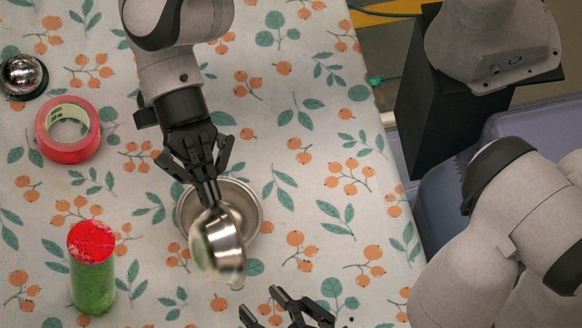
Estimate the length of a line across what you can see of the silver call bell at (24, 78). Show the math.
Real size ≈ 7.6 cm
Opposite edges: (24, 53), (24, 101)
Size in pixels = 101 − 53 = 48 px
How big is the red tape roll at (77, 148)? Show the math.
Real size ≈ 10.9 cm
Opposite edges: (64, 95), (70, 164)
Size in pixels = √((70 − 64)² + (164 − 95)²) = 69 px
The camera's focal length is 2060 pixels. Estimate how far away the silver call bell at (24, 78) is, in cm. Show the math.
Depth = focal length × real size ÷ size in pixels = 2060 × 7.6 ÷ 48 = 326.2 cm
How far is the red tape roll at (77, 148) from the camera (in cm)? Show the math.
Depth = focal length × real size ÷ size in pixels = 2060 × 10.9 ÷ 69 = 325.4 cm
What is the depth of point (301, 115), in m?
3.285
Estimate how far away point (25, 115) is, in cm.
325.0
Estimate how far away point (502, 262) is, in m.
2.503
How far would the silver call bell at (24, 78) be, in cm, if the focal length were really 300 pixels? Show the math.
Depth = focal length × real size ÷ size in pixels = 300 × 7.6 ÷ 48 = 47.5 cm
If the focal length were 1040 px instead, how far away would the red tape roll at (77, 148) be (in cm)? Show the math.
Depth = focal length × real size ÷ size in pixels = 1040 × 10.9 ÷ 69 = 164.3 cm
